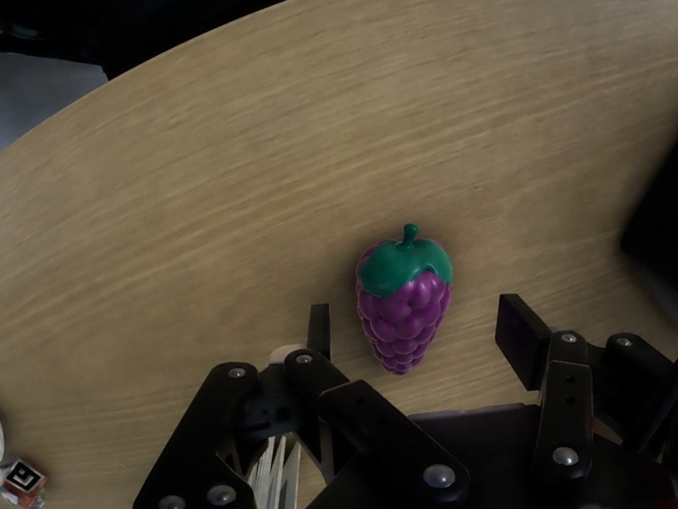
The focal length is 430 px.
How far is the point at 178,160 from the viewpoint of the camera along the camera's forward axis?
19.4cm

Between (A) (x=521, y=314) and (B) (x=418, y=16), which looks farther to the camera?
(B) (x=418, y=16)

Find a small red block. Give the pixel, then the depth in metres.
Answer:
[19, 488], 0.235 metres

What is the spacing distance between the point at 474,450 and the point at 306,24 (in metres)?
0.18

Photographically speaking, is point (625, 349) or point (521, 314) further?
point (521, 314)

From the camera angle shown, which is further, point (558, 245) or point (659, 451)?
point (558, 245)

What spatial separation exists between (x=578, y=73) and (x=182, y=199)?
0.695ft

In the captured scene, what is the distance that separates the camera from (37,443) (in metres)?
0.25

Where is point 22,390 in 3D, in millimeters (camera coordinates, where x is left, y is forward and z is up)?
(224, 236, -95)

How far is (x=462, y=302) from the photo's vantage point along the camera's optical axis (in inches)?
8.75

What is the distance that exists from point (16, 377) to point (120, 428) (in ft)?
0.28

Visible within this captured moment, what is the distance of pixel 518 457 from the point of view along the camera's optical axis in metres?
0.08

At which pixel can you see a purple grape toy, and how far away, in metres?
(403,334), 0.181 metres

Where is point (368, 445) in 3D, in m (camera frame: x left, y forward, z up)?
(-0.006, 0.078, -0.037)

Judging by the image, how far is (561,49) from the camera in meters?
0.18

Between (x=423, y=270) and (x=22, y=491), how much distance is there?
1.112 ft

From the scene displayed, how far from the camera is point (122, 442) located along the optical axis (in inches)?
9.83

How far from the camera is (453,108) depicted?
7.52 inches

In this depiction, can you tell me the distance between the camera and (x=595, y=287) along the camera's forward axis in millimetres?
223
